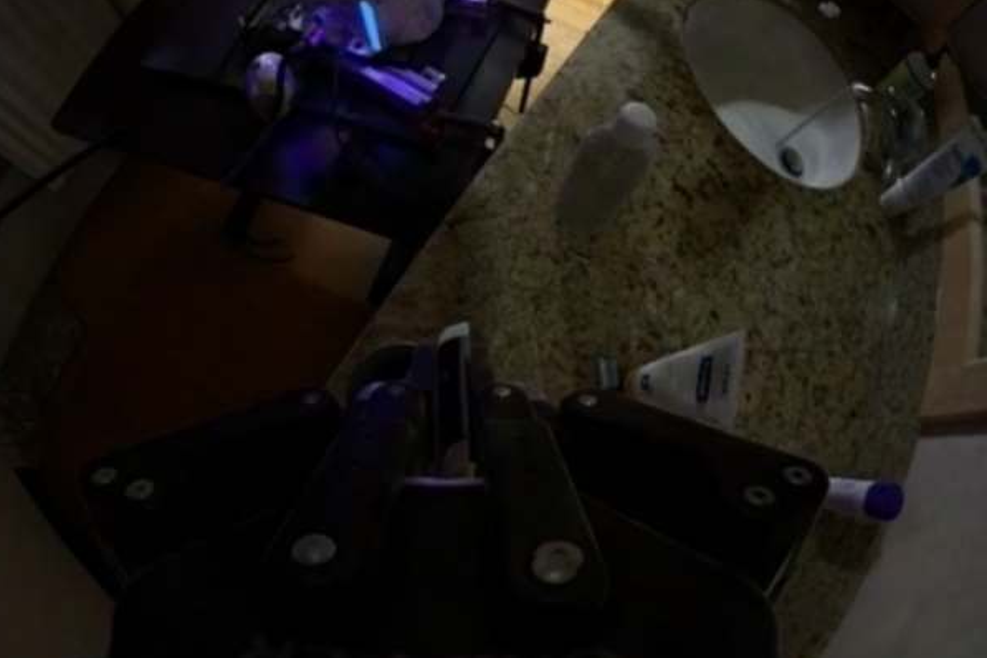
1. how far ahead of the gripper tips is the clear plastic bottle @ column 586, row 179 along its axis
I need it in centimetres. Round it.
21
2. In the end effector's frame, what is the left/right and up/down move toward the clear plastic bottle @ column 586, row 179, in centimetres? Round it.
10 to the right, then 7 up
